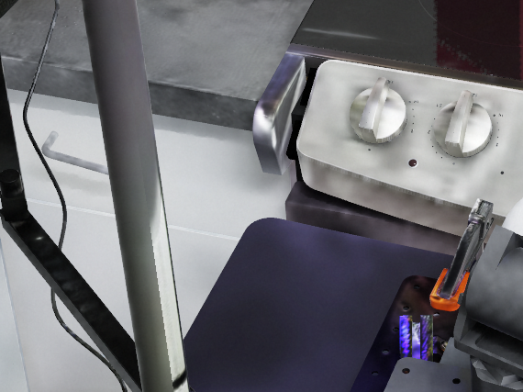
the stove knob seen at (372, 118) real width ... 0.05 m
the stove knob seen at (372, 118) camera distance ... 2.15 m
